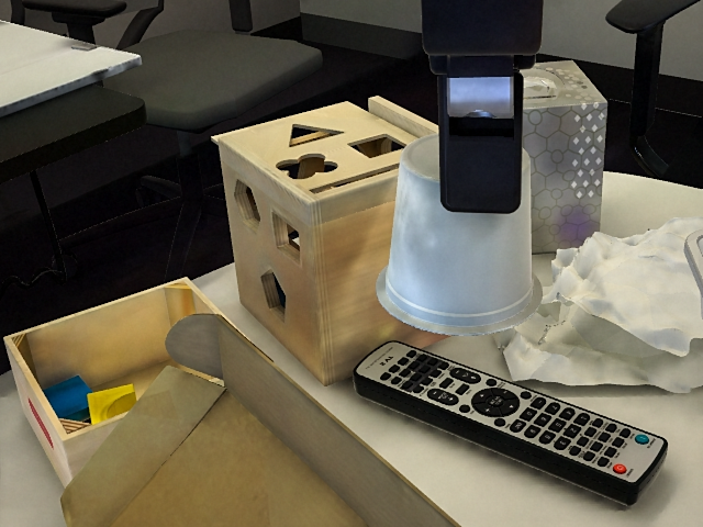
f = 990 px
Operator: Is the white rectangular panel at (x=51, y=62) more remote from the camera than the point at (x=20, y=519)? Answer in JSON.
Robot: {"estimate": true}
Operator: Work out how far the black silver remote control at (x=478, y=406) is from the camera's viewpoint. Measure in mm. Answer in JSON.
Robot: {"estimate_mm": 619}
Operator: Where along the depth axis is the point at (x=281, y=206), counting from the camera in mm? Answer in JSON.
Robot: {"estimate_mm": 655}
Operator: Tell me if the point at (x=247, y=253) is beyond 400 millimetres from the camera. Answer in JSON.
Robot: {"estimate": true}
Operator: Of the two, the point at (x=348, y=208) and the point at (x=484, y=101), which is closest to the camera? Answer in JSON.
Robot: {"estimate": "point at (x=484, y=101)"}
